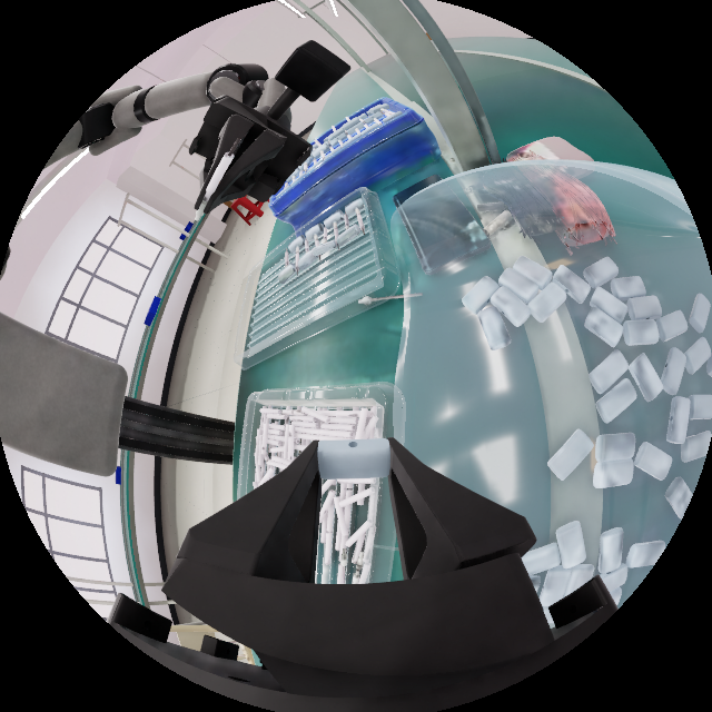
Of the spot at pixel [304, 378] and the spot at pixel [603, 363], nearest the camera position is the spot at pixel [603, 363].
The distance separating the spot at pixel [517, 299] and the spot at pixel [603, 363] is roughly 0.084 metres.
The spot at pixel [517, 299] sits 0.163 metres from the camera.
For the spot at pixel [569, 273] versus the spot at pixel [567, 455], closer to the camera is the spot at pixel [567, 455].
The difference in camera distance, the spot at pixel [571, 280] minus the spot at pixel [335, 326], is -0.151 metres.
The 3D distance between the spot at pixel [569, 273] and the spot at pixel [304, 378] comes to 0.292 metres.
